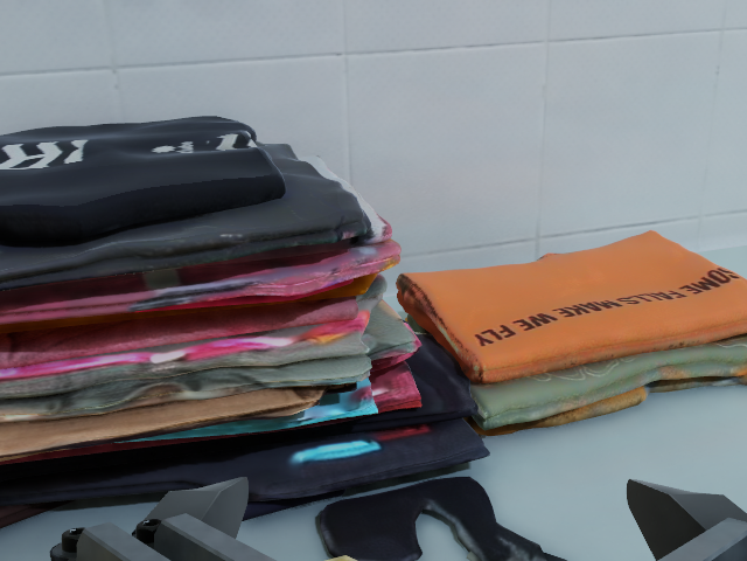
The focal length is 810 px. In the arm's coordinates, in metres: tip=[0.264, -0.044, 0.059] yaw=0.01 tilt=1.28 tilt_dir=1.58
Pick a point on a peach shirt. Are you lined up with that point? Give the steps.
Peach shirt: at (47, 437)
Spot straight below the gripper: below the image
Gap right in the image ≈ -0.196 m
Gap up in the image ≈ 0.167 m
Image right, in the arm's axes = (cos(yaw), sin(yaw)) = (cos(0.01), sin(0.01)) = (1.000, 0.010)
Image up, in the arm's axes = (-sin(yaw), cos(yaw)) = (-0.010, 1.000)
Move = gap right × image right + gap up × image up = -0.196 × (1.000, 0.010) + 0.167 × (-0.010, 1.000) = (-0.198, 0.165) m
New position = tip + move = (0.264, -0.044) + (-0.198, 0.165) = (0.066, 0.121) m
Length of the move = √((-0.198)² + 0.165²) = 0.258 m
Lined up (within 0.02 m)? 0.258 ≥ 0.02, so no
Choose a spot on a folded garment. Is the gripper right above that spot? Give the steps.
Folded garment: at (258, 345)
Spot straight below the gripper: below the image
Gap right in the image ≈ -0.093 m
Gap up in the image ≈ 0.230 m
Image right, in the arm's axes = (cos(yaw), sin(yaw)) = (cos(0.01), sin(0.01)) = (1.000, 0.010)
Image up, in the arm's axes = (-sin(yaw), cos(yaw)) = (-0.010, 1.000)
Move = gap right × image right + gap up × image up = -0.093 × (1.000, 0.010) + 0.230 × (-0.010, 1.000) = (-0.095, 0.229) m
New position = tip + move = (0.264, -0.044) + (-0.095, 0.229) = (0.169, 0.185) m
Length of the move = √((-0.095)² + 0.229²) = 0.248 m
Lined up (within 0.02 m)? 0.248 ≥ 0.02, so no
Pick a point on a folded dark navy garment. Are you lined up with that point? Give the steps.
Folded dark navy garment: at (358, 465)
Spot straight below the gripper: below the image
Gap right in the image ≈ -0.036 m
Gap up in the image ≈ 0.221 m
Image right, in the arm's axes = (cos(yaw), sin(yaw)) = (cos(0.01), sin(0.01)) = (1.000, 0.010)
Image up, in the arm's axes = (-sin(yaw), cos(yaw)) = (-0.010, 1.000)
Move = gap right × image right + gap up × image up = -0.036 × (1.000, 0.010) + 0.221 × (-0.010, 1.000) = (-0.038, 0.221) m
New position = tip + move = (0.264, -0.044) + (-0.038, 0.221) = (0.226, 0.177) m
Length of the move = √((-0.038)² + 0.221²) = 0.224 m
Lined up (within 0.02 m)? 0.224 ≥ 0.02, so no
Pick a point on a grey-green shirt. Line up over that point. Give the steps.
Grey-green shirt: at (384, 323)
Spot straight below the gripper: below the image
Gap right in the image ≈ -0.019 m
Gap up in the image ≈ 0.277 m
Image right, in the arm's axes = (cos(yaw), sin(yaw)) = (cos(0.01), sin(0.01)) = (1.000, 0.010)
Image up, in the arm's axes = (-sin(yaw), cos(yaw)) = (-0.010, 1.000)
Move = gap right × image right + gap up × image up = -0.019 × (1.000, 0.010) + 0.277 × (-0.010, 1.000) = (-0.022, 0.277) m
New position = tip + move = (0.264, -0.044) + (-0.022, 0.277) = (0.242, 0.233) m
Length of the move = √((-0.022)² + 0.277²) = 0.278 m
Lined up before moving (within 0.02 m)? 0.278 ≥ 0.02, so no
